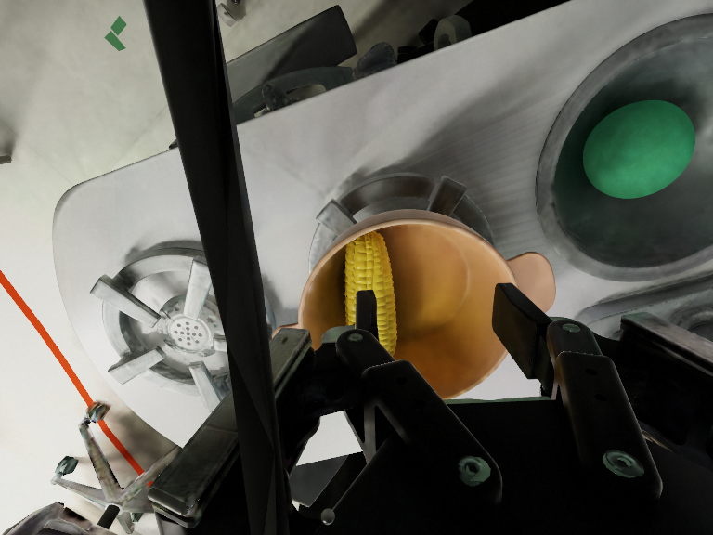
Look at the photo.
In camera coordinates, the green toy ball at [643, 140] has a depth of 24.6 centimetres.
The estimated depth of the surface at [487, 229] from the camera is 26.1 centimetres.
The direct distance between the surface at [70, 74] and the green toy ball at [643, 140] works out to 132.7 centimetres.
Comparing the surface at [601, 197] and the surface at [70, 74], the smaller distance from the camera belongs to the surface at [601, 197].
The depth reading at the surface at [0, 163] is 113.3 centimetres.
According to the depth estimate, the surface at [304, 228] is 27.6 centimetres from the camera.
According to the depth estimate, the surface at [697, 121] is 27.8 centimetres from the camera.
